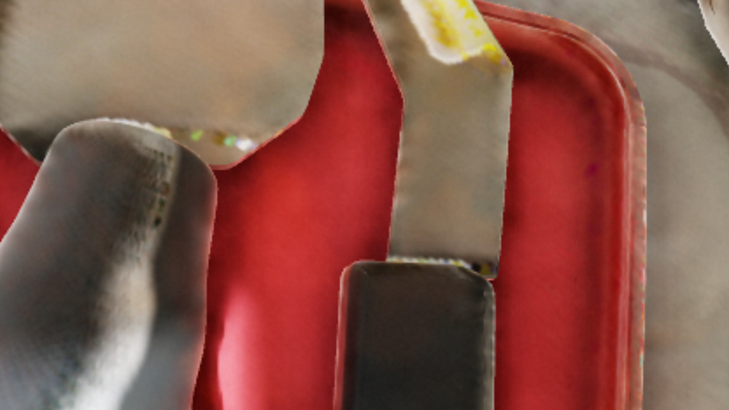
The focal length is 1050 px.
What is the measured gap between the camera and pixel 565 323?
112mm

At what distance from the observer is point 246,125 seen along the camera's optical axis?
0.313 feet

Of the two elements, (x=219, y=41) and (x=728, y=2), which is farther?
(x=728, y=2)

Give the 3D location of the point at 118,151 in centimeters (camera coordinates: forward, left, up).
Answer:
(8.4, 2.0, 0.4)

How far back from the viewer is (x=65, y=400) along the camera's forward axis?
73mm

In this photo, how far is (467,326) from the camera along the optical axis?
3.82 inches

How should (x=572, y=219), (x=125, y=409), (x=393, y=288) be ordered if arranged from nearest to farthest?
1. (x=125, y=409)
2. (x=393, y=288)
3. (x=572, y=219)

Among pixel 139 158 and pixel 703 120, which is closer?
pixel 139 158

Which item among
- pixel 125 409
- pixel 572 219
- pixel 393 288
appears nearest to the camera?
pixel 125 409

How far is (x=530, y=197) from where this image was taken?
4.54 inches

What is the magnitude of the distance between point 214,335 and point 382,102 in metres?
0.031

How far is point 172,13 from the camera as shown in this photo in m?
0.098

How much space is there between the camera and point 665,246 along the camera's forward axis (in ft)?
0.398

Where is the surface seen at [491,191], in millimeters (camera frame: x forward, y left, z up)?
(105, -13, 1)

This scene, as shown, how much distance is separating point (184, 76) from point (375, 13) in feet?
0.072

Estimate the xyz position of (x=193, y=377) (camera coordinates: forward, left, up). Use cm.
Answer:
(8.4, 1.4, -1.4)

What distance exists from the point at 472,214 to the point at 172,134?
0.031 meters

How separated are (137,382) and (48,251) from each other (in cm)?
1.2

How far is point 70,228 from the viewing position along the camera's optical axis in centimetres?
8.0

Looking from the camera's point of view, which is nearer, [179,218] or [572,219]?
[179,218]

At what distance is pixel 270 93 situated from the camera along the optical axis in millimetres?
97

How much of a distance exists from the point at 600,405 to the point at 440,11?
0.043 m

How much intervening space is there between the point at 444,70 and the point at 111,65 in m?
0.033
